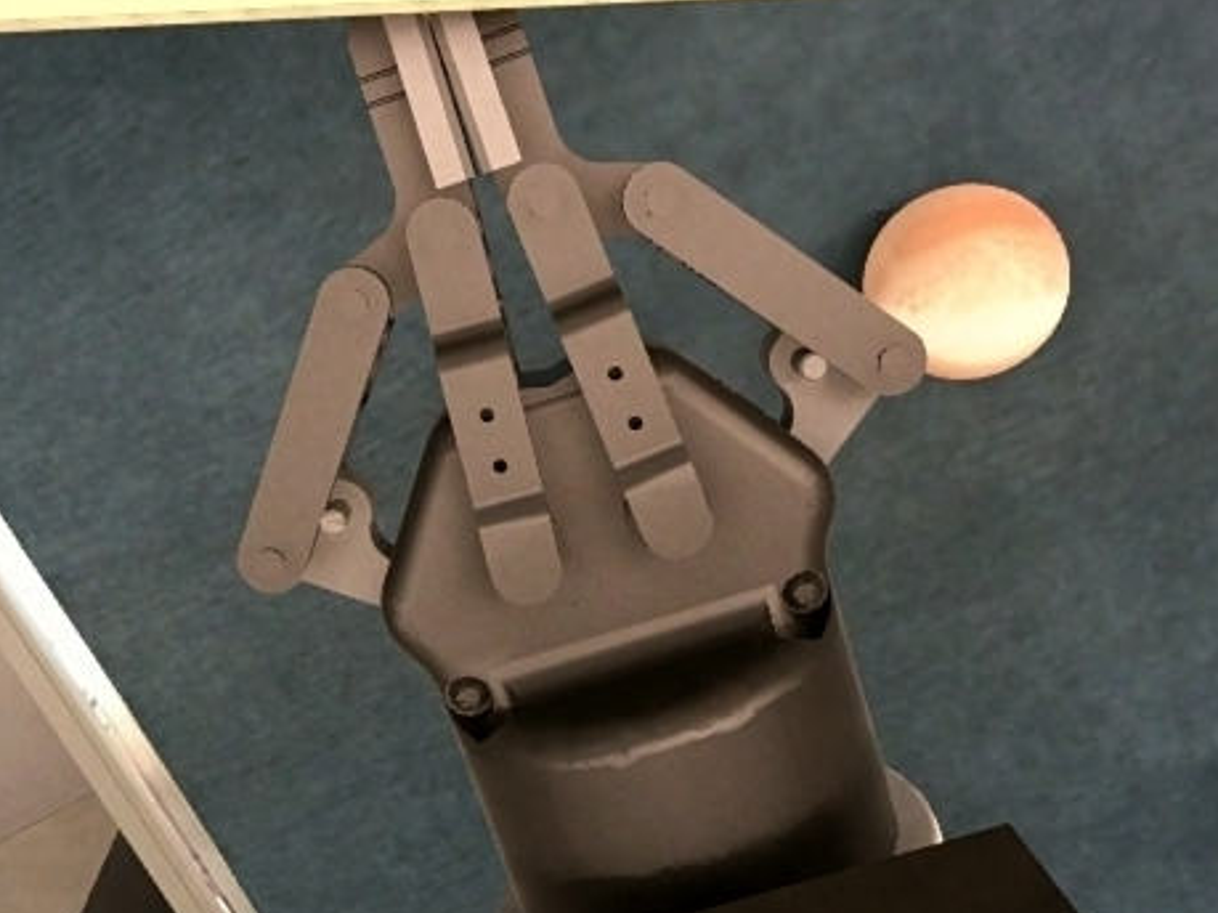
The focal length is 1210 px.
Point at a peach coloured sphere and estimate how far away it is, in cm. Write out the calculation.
Position in the image: (940, 269)
Opposite edges: (912, 202), (1033, 352)
Span in pixels = √((1033 - 912)² + (352 - 202)²) = 193 px
Real span ≈ 6.2 cm
Depth = focal length · real span / span in pixels = 1210 · 6.2 / 193 = 38.9 cm
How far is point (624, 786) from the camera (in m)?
0.19
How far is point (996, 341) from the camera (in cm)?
37.8
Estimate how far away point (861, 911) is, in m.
0.17
